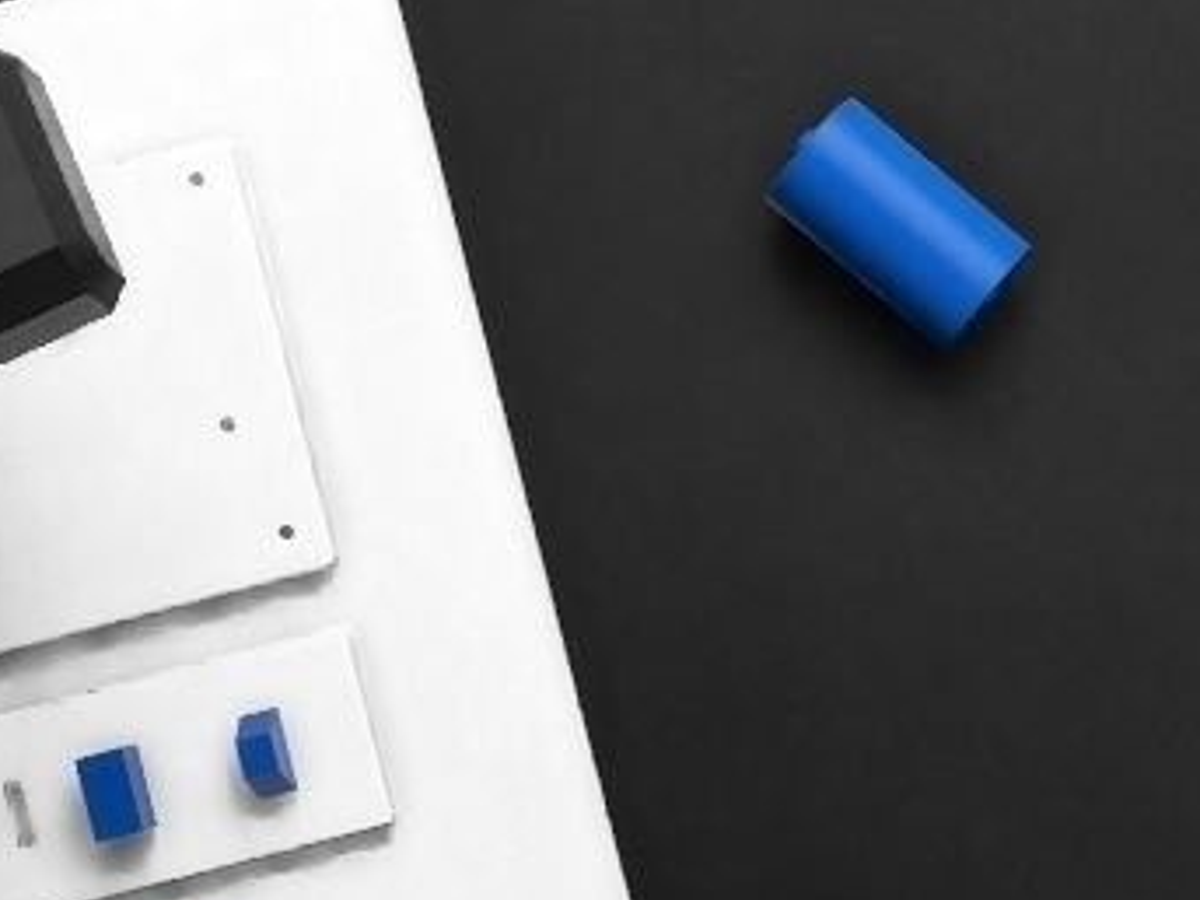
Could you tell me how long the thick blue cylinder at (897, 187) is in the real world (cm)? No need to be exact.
6
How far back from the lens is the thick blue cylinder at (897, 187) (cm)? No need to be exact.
84
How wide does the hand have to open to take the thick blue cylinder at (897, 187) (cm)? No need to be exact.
3
